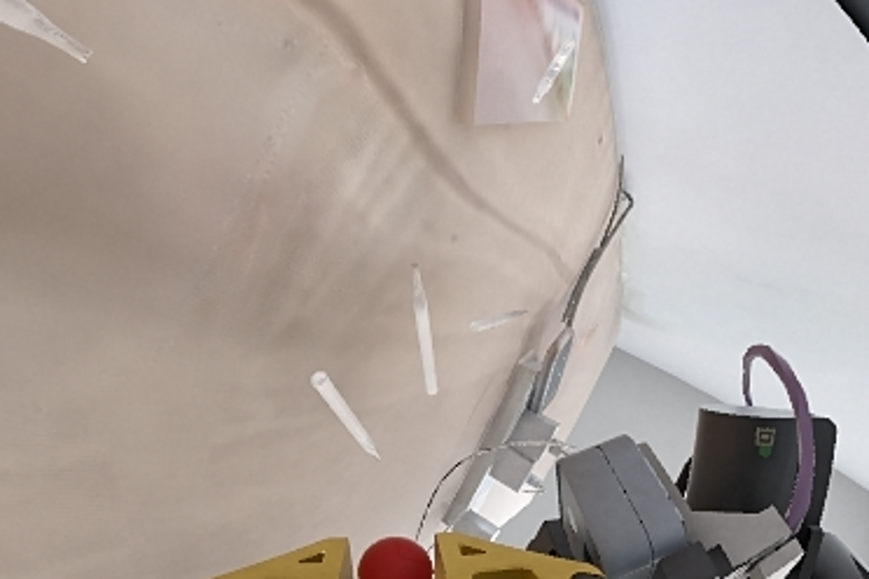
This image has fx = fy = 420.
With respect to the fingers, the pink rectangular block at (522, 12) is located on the right.
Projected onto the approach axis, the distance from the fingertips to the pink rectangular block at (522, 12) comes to 5.3 inches.
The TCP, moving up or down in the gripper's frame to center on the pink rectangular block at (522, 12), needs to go 6.9 inches up.
